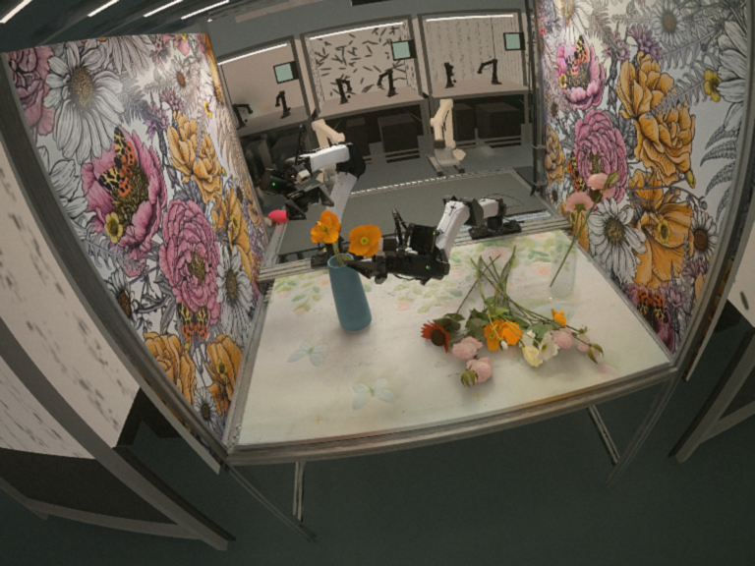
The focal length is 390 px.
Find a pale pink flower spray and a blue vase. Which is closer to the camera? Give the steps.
Pale pink flower spray: at (476, 367), depth ≈ 85.9 cm
Blue vase: at (352, 290), depth ≈ 102.0 cm
Comparison: 85.9 < 102.0
Closer: pale pink flower spray
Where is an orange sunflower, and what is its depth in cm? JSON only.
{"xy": [435, 333], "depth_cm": 98.9}
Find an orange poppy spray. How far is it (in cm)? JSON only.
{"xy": [358, 235], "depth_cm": 75.5}
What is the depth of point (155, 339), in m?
0.717
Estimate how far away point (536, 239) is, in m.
1.334
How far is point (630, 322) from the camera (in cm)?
92.1
